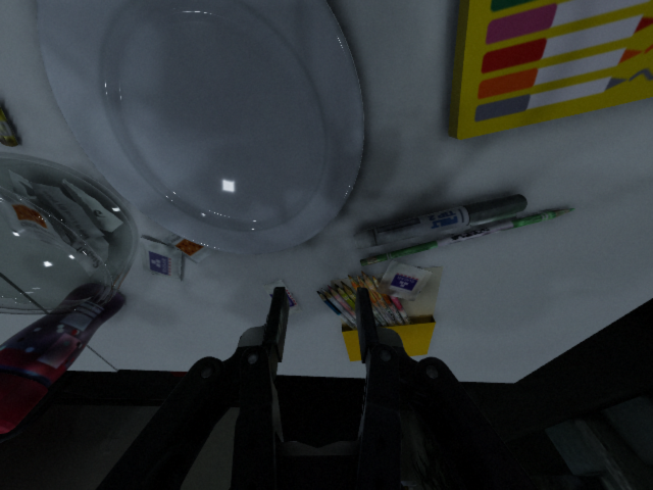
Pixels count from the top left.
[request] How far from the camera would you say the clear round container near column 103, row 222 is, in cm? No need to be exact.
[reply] About 14 cm
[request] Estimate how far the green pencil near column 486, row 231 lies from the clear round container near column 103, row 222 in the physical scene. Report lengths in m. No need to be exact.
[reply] About 0.30 m
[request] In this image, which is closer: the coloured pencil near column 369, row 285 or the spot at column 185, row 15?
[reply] The spot at column 185, row 15
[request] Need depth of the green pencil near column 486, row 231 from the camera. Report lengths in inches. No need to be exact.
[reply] About 7 in
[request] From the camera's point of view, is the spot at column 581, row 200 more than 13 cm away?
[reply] Yep
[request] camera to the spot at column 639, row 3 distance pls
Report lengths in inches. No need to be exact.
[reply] About 4 in
